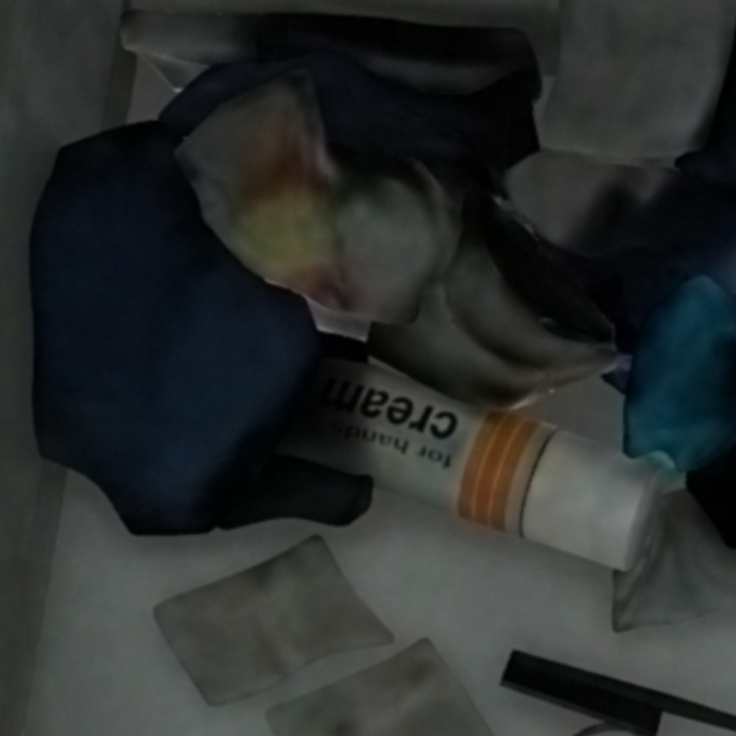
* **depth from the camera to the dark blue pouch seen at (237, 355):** 45 in
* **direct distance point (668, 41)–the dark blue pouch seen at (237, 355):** 5 in
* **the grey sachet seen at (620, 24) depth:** 45 in
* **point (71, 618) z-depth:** 45 in
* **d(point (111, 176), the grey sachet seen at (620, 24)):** 5 in
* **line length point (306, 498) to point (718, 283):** 5 in
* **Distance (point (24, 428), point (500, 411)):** 5 in
